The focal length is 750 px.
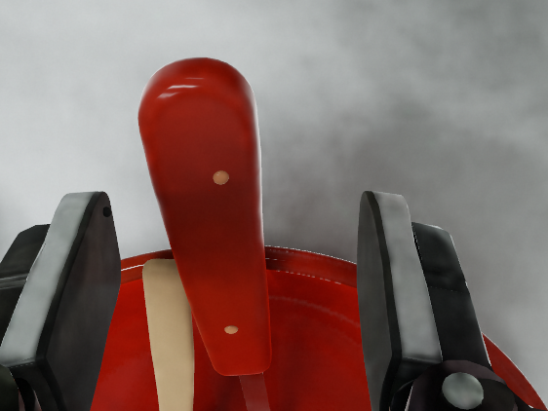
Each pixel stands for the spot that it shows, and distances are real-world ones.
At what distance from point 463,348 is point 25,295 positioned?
59 mm

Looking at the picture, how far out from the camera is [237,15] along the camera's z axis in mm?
197

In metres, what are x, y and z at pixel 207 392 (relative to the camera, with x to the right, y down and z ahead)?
(-0.020, 0.056, 0.225)

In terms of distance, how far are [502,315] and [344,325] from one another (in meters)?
0.047

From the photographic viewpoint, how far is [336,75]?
0.201 metres

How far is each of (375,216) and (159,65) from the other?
106 mm

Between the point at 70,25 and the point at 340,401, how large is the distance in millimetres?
132

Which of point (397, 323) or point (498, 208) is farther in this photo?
point (498, 208)

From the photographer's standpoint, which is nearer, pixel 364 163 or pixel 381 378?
pixel 381 378

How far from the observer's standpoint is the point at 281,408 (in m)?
0.225

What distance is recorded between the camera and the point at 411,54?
199 mm

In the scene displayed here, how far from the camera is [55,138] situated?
0.682 ft

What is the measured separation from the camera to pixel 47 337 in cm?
9.6

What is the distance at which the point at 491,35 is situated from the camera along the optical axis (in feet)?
0.645

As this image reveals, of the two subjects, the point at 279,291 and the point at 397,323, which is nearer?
the point at 397,323

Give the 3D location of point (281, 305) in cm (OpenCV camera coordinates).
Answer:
(0.2, 2.8, 21.2)

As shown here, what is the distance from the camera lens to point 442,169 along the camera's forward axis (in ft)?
0.679
